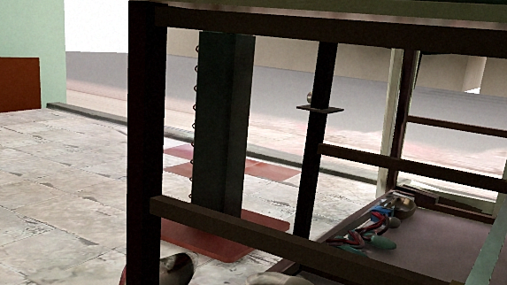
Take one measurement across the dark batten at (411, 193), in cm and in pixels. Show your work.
True size ≈ 20.7 cm
Opposite edges: (394, 188), (437, 201)
Size in pixels = √((437 − 394)² + (201 − 188)²) = 45 px
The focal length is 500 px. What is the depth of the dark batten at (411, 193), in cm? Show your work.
Distance from the camera = focal length × true size ÷ size in pixels = 500 × 20.7 ÷ 45 = 230.0 cm
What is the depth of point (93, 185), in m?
2.463
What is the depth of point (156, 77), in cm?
83.7
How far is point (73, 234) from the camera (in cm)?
187.4
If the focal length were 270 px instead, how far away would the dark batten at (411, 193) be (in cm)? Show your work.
Distance from the camera = focal length × true size ÷ size in pixels = 270 × 20.7 ÷ 45 = 124.2 cm
